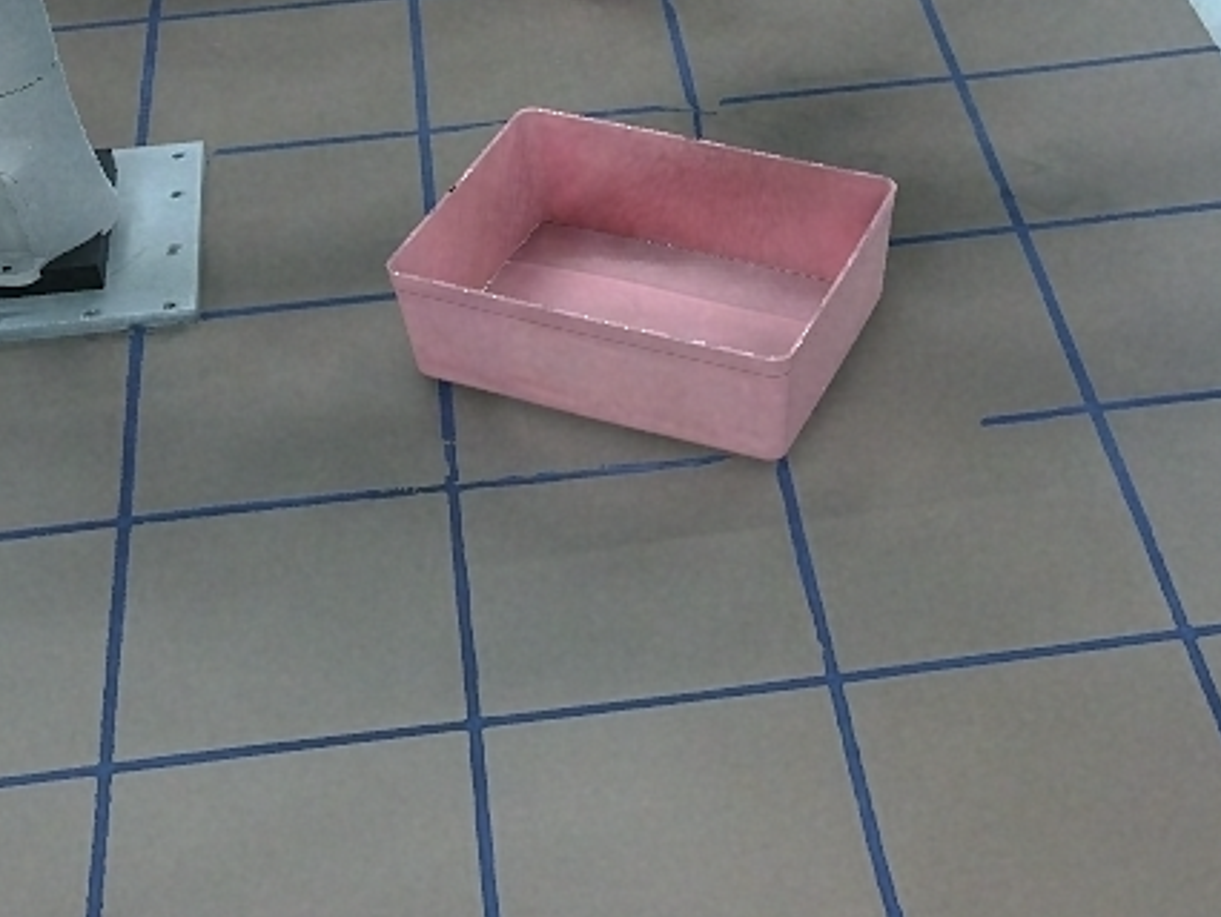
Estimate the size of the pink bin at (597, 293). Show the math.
Real size ≈ 34.7 cm
Opposite edges: (410, 235), (862, 326)
Size in the image = √((862 - 410)² + (326 - 235)²) = 461 px
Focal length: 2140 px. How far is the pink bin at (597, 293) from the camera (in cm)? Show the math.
Depth = focal length · real size / size in the image = 2140 · 34.7 / 461 = 161.1 cm
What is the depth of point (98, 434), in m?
1.612
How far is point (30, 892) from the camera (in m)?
1.312
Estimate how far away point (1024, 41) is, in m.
1.950
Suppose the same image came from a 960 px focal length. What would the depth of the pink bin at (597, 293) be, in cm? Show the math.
Depth = focal length · real size / size in the image = 960 · 34.7 / 461 = 72.3 cm
